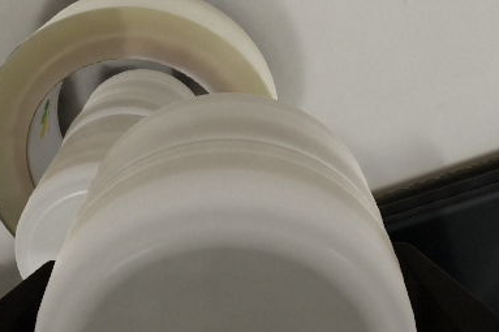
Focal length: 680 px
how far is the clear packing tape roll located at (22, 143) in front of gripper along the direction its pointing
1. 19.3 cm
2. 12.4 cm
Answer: 2
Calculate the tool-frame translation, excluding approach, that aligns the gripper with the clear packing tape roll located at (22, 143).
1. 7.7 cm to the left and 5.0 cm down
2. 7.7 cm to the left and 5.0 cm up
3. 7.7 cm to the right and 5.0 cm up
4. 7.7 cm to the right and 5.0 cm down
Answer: 1
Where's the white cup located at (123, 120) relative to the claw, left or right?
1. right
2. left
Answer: 2
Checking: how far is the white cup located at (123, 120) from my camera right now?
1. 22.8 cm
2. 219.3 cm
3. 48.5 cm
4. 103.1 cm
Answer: 1
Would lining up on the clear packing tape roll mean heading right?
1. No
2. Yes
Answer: 1
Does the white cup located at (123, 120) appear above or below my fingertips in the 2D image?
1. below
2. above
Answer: 2
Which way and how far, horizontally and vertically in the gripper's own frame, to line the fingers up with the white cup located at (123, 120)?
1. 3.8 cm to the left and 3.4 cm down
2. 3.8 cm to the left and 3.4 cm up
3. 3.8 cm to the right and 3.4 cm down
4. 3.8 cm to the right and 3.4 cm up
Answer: 1
